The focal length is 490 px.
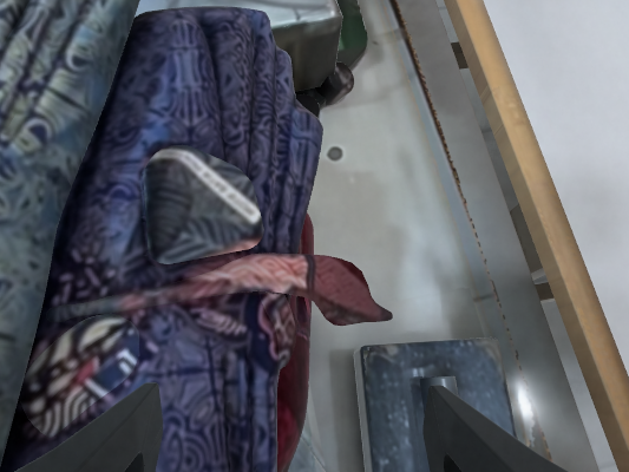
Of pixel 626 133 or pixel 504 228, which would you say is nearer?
pixel 626 133

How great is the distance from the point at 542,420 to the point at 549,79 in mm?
251

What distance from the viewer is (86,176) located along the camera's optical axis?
20.3 centimetres

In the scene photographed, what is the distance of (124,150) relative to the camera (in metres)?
0.203

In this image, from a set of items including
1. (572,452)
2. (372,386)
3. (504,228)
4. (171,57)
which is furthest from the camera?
(504,228)

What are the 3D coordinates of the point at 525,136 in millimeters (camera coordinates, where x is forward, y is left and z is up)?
(339, -144, 68)

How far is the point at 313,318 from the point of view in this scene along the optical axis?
0.391m

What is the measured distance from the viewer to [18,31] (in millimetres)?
165

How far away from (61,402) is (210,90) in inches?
5.42

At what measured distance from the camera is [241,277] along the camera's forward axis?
0.638 feet

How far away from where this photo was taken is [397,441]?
1.066 ft

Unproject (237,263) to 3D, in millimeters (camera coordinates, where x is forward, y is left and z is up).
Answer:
(197, 31, -11)

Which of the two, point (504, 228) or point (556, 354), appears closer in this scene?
point (556, 354)

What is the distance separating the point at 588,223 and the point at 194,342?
0.257 m

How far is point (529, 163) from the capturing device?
13.08 inches

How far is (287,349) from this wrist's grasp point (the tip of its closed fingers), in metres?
0.101

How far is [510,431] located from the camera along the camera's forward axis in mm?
331

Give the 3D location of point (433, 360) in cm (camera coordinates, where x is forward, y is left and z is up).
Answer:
(34.3, -8.3, -8.7)

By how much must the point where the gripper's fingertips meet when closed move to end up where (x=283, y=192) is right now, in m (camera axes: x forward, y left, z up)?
(0.118, 0.010, 0.059)

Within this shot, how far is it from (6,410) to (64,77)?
0.367ft

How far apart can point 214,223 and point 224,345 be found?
0.050 meters

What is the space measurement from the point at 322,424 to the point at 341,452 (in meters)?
0.024

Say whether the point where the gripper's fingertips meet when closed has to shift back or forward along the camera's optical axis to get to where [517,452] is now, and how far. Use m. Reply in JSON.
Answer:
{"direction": "back", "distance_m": 0.034}

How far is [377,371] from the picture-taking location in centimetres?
33.9

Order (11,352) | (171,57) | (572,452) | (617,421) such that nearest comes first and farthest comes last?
(11,352), (171,57), (617,421), (572,452)

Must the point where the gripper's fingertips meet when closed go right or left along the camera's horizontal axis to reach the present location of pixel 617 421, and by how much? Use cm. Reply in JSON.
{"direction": "right", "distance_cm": 17.6}

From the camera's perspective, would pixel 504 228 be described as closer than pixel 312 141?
No
